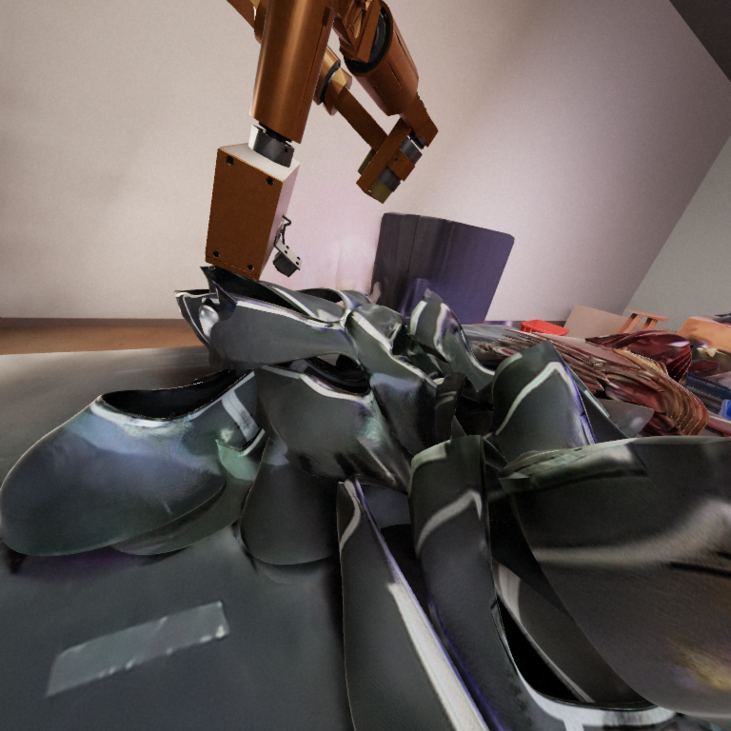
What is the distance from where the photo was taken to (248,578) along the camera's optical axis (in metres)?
0.170

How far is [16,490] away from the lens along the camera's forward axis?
6.31 inches

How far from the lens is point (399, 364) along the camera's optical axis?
10.43 inches

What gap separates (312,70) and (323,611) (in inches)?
14.68

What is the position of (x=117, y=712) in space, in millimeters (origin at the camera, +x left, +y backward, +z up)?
(111, -120, -155)

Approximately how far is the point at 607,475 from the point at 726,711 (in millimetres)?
99

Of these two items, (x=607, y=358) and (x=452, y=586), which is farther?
(x=607, y=358)

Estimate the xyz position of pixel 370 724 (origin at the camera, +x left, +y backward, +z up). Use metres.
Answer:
(-0.002, -0.113, -0.150)

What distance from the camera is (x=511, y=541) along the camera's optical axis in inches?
8.62

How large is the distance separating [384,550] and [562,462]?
0.318 feet

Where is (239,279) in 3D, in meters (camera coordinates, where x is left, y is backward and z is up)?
(0.127, -0.271, 0.086)

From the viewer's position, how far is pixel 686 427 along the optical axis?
0.439 meters

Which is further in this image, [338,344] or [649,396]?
[649,396]

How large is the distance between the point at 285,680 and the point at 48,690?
105 millimetres

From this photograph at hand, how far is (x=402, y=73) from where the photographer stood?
0.311m

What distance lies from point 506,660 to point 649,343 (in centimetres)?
70.9

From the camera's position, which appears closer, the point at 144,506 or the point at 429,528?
the point at 429,528

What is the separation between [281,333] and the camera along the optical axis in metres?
0.230

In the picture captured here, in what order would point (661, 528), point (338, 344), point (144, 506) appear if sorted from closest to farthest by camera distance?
point (661, 528) < point (144, 506) < point (338, 344)

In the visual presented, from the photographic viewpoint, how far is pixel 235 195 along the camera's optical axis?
0.197 meters

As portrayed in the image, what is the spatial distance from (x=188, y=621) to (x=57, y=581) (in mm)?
83

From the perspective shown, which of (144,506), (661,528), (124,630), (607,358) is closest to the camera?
(661,528)

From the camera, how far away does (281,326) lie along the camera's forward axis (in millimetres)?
231
